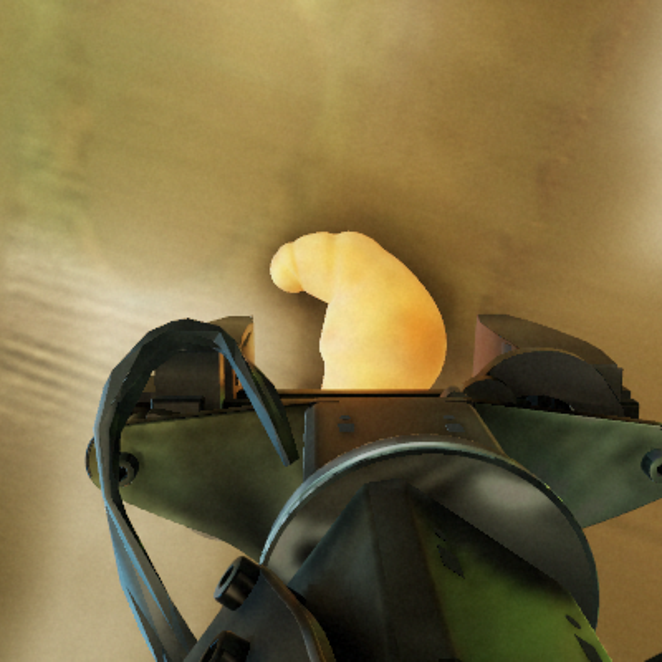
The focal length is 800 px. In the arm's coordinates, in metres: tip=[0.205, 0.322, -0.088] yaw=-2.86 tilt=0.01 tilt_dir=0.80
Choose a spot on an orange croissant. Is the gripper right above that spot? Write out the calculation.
Orange croissant: at (359, 350)
Where the gripper would land: (364, 357)
Error right in the image: about -0.002 m
Error up in the image: about 0.002 m
Image right, in the arm's axes = (cos(yaw), sin(yaw)) = (cos(-2.86), sin(-2.86)) = (-0.961, -0.278)
Image up, in the arm's axes = (-sin(yaw), cos(yaw)) = (0.278, -0.961)
Move = error right * image right + error up * image up = -0.002 * (-0.961, -0.278) + 0.002 * (0.278, -0.961) = (0.002, -0.001) m
Goal = tip + move = (0.205, 0.322) + (0.002, -0.001) = (0.207, 0.321) m
Distance to move = sqrt(0.002^2 + (-0.001)^2) = 0.002 m
Lined up (within 0.02 m)? 0.002 < 0.02, so yes
